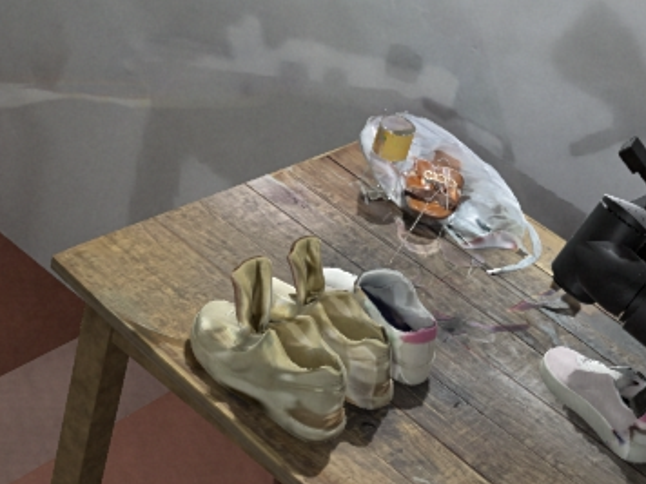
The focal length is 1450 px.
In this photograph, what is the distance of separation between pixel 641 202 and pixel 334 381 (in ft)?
1.904

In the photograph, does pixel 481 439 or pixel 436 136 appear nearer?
pixel 481 439

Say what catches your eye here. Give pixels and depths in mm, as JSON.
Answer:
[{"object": "beige sneaker", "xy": [309, 367], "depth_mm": 2138}, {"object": "white plastic bag", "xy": [494, 218], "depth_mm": 2578}, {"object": "yellow cylinder", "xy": [381, 174], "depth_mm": 2578}]

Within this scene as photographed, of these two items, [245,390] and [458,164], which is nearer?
[245,390]

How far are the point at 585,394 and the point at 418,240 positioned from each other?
17.95 inches

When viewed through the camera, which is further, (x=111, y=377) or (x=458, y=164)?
(x=458, y=164)

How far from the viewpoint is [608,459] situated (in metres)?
2.199

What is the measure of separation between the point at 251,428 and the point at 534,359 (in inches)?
20.84

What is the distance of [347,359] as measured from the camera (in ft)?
6.989

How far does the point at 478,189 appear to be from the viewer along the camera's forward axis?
2625 millimetres

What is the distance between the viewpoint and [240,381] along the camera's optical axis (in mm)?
2109

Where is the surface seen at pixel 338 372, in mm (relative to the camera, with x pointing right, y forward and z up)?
(22, 2039, -182)

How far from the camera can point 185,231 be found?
7.913 ft

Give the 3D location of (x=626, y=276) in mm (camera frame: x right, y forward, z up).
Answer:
(365, 1729, -42)

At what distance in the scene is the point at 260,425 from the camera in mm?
2085

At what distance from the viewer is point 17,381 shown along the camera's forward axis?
3538mm

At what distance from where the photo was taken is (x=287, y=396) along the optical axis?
206.5 cm

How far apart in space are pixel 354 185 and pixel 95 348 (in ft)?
1.904
